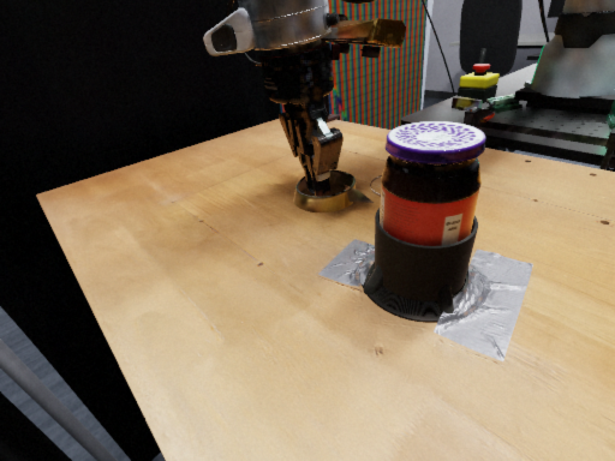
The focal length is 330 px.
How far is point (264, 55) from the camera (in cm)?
33.6
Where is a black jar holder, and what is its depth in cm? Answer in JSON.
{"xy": [407, 265], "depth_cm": 25.7}
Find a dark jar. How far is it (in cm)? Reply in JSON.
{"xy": [434, 199], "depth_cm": 22.4}
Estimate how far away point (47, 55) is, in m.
0.556
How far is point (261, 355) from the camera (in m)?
0.253
